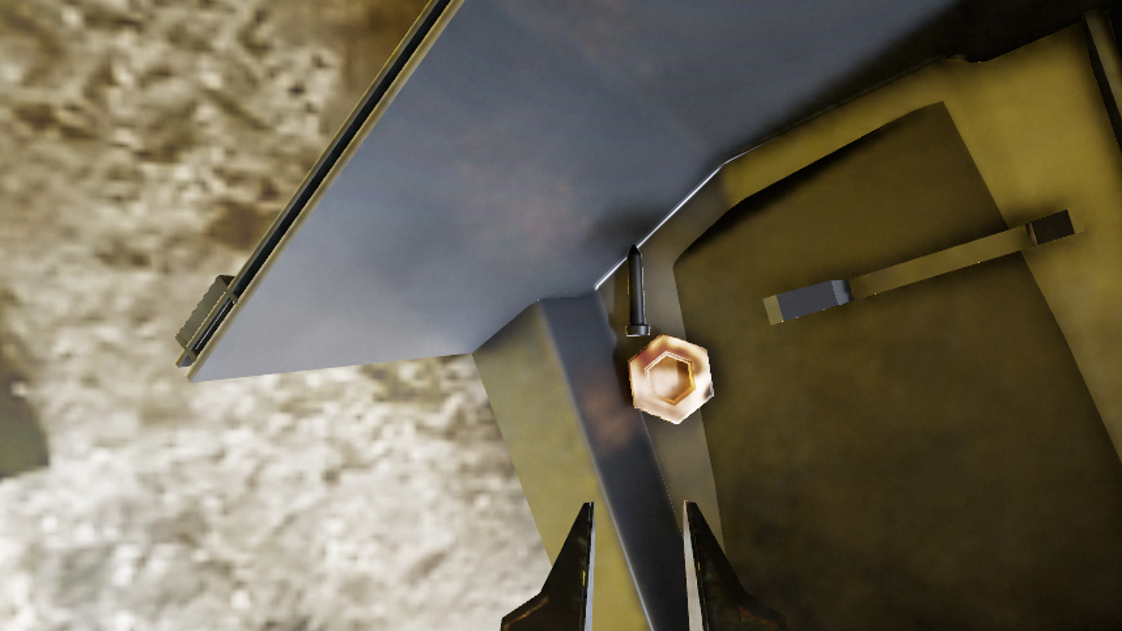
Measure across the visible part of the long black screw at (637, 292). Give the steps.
Actual size ≈ 2.7 cm
Edges: (637, 247), (637, 336)
Size in pixels = 336 − 247 = 89 px
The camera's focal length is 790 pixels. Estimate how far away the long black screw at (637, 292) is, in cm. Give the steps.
Distance from the camera = focal length × actual size ÷ size in pixels = 790 × 2.7 ÷ 89 = 24.0 cm
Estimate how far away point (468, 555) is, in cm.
25.3
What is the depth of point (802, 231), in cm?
22.8
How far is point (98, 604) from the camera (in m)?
0.235
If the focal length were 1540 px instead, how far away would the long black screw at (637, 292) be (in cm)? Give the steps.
Distance from the camera = focal length × actual size ÷ size in pixels = 1540 × 2.7 ÷ 89 = 46.7 cm
